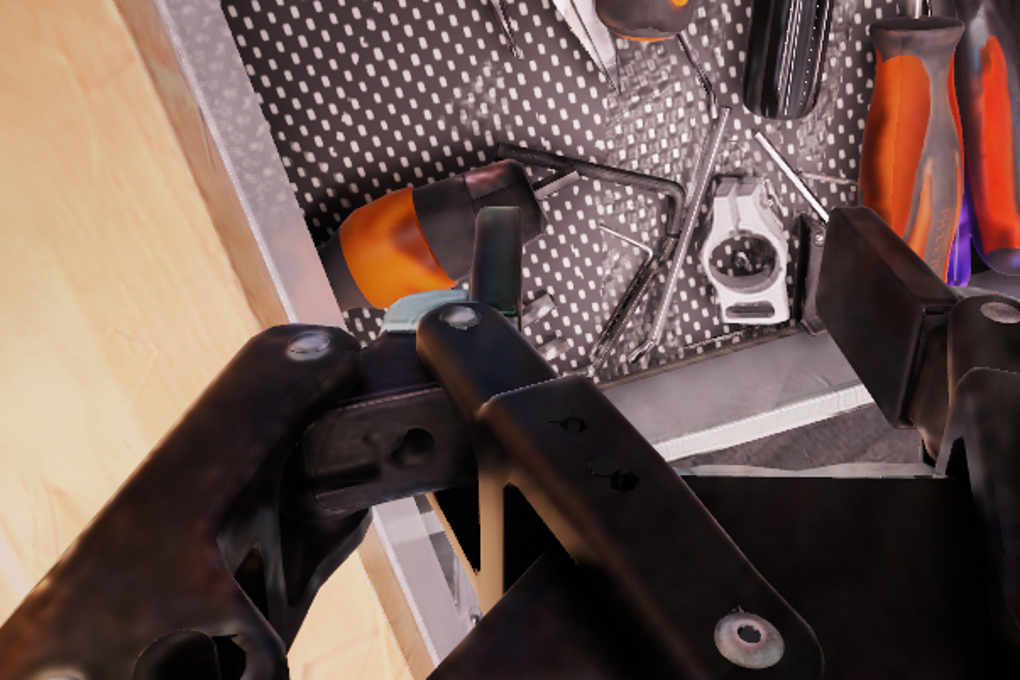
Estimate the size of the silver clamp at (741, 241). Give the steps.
Physical size ≈ 5.3 cm
Endpoints: (740, 176), (744, 322)
Apparent size = √((744 - 740)² + (322 - 176)²) = 146 px
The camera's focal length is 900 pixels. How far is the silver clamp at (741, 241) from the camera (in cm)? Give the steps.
Distance = focal length · physical size / apparent size = 900 · 5.3 / 146 = 32.7 cm
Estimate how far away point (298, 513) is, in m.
0.109
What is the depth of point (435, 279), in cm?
28.2
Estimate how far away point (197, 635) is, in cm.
6.7
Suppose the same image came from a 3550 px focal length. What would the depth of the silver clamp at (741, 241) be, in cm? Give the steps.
Distance = focal length · physical size / apparent size = 3550 · 5.3 / 146 = 128.9 cm
